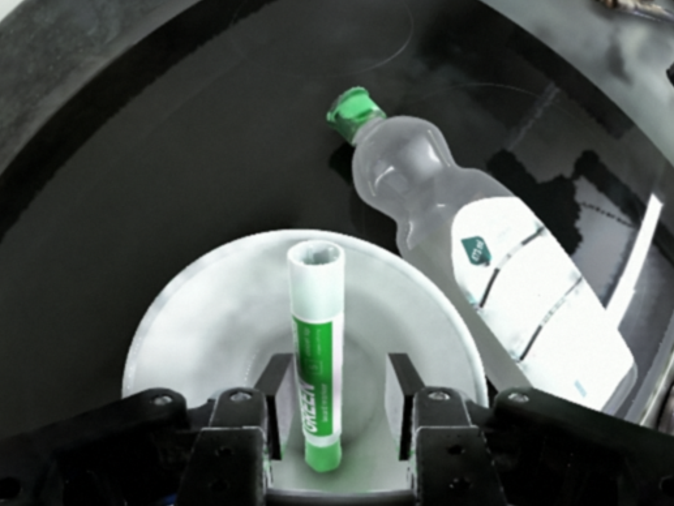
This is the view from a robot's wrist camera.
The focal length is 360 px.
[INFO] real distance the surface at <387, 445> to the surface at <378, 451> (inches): 0.2
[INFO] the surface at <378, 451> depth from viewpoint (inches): 6.2
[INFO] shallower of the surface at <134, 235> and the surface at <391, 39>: surface at <134, 235>
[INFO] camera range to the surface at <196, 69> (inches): 9.7
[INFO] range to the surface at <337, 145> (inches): 8.8
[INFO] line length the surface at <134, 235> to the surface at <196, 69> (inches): 5.6
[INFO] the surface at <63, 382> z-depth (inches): 7.1
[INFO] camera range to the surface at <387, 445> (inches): 6.2
